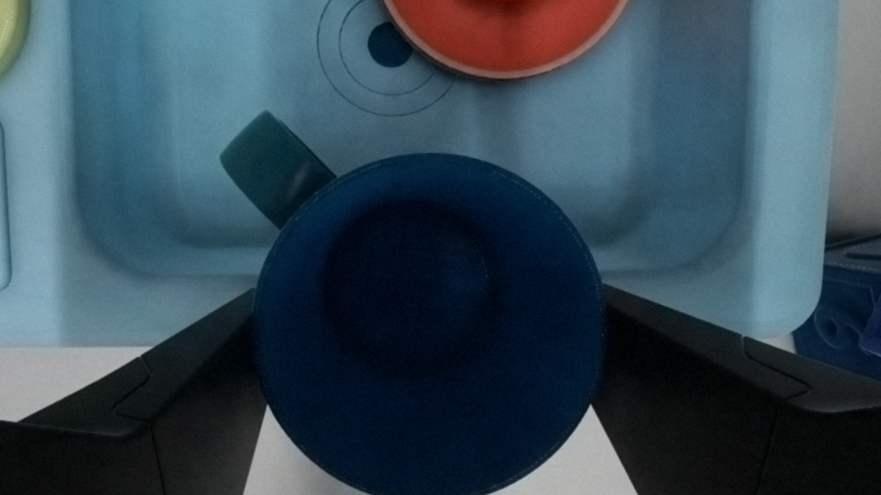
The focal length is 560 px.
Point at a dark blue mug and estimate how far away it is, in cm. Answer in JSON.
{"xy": [482, 323], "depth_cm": 12.9}
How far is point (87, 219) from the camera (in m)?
0.168
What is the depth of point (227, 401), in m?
0.080
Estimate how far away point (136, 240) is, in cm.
18.8
